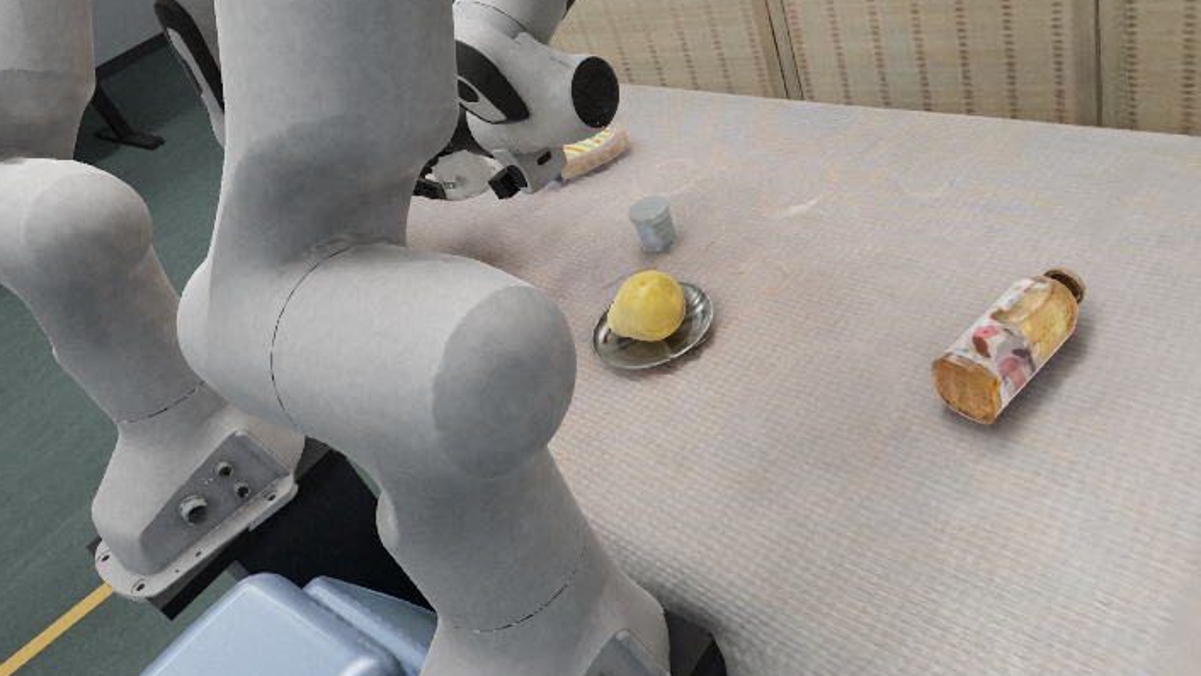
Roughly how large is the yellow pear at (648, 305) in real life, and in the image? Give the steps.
True size ≈ 7.8 cm
Edges: (610, 308), (685, 303)
Size in the image = √((685 - 610)² + (308 - 303)²) = 75 px
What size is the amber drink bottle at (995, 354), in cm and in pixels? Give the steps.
True size ≈ 14.7 cm
Edges: (949, 406), (1061, 282)
Size in the image = √((1061 - 949)² + (406 - 282)²) = 167 px
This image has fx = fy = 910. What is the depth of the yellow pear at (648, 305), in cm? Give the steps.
Depth = focal length × true size / size in the image = 910 × 7.8 / 75 = 94.6 cm
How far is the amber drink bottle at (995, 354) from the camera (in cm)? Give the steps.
Depth = focal length × true size / size in the image = 910 × 14.7 / 167 = 80.1 cm
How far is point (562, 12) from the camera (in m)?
0.917
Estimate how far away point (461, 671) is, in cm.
58.4
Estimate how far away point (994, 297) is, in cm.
89.0
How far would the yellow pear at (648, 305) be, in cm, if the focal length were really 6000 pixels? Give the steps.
Depth = focal length × true size / size in the image = 6000 × 7.8 / 75 = 624.0 cm
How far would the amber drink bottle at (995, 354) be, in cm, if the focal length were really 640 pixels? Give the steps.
Depth = focal length × true size / size in the image = 640 × 14.7 / 167 = 56.3 cm
